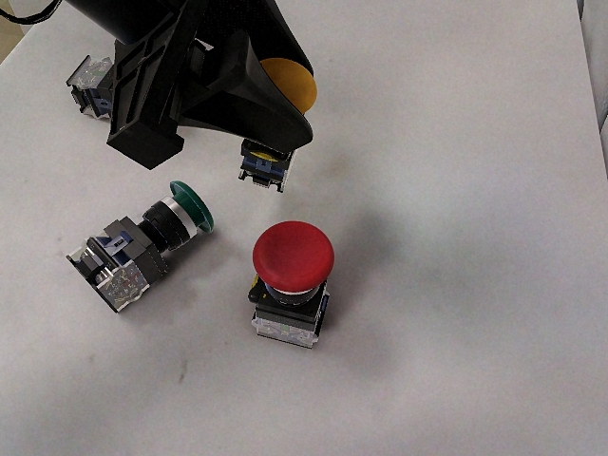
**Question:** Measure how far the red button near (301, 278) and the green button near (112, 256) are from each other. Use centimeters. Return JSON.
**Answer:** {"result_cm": 11.4}

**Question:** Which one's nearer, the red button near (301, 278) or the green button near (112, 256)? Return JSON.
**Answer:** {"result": "red button"}

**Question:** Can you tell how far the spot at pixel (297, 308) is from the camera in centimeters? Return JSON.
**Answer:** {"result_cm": 26.5}

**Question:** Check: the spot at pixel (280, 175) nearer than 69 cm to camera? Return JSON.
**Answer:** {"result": true}

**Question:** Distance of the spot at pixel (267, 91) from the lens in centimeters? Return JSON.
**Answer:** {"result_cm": 22.7}

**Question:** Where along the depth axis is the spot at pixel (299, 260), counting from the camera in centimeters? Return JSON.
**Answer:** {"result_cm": 23.6}

